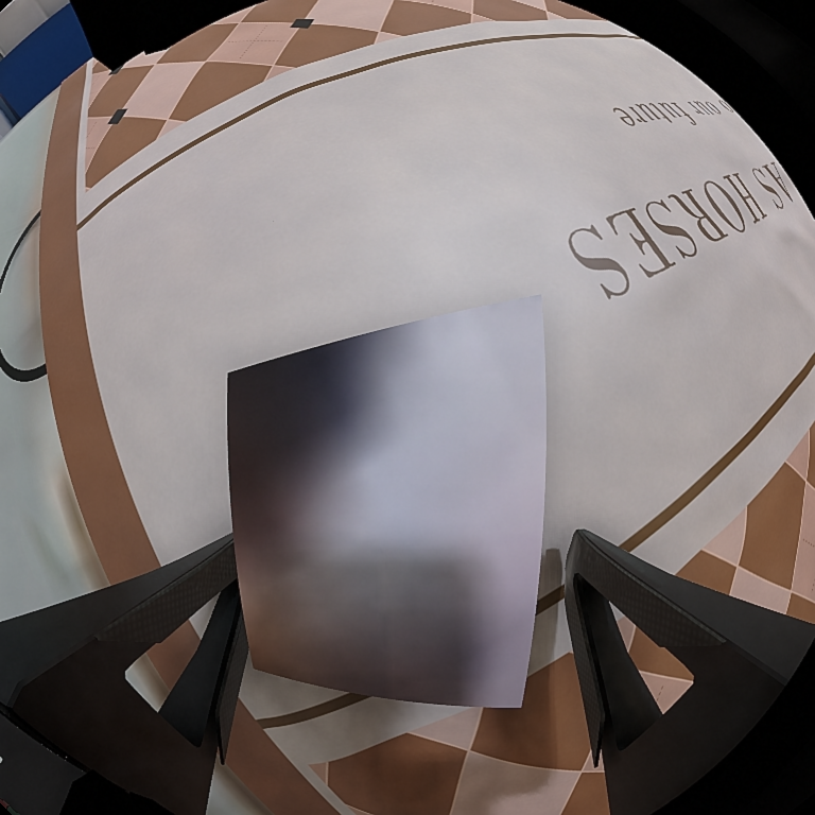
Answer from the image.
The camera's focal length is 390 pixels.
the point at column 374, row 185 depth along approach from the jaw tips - 7.1 cm.
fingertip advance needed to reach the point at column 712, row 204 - 8.1 cm.
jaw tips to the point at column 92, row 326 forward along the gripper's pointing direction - 4.6 cm.
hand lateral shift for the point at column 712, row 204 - Right: 14.3 cm.
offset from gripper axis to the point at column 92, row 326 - Left: 12.8 cm, then up: 5.8 cm.
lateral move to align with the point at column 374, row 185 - Left: 1.4 cm.
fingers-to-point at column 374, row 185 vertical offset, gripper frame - Up: 10.0 cm.
